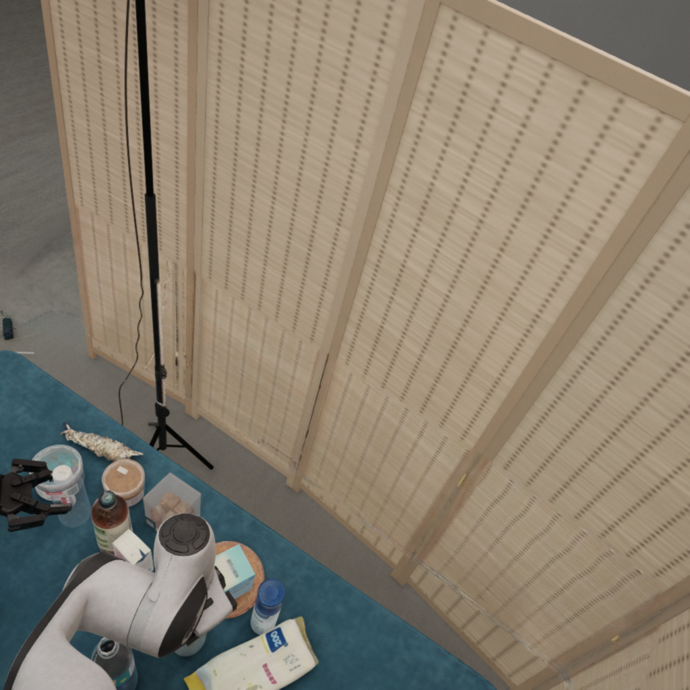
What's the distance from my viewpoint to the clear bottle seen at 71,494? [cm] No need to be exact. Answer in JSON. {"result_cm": 113}
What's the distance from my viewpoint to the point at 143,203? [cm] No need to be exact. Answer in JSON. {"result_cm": 171}
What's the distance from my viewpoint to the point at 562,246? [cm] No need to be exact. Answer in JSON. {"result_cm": 105}
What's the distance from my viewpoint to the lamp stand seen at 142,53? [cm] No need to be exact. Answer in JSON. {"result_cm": 110}
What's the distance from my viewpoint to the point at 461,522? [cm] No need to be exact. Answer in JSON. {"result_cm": 165}
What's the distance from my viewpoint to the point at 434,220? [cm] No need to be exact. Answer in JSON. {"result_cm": 120}
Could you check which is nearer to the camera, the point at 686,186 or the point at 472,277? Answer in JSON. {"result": "point at 686,186"}
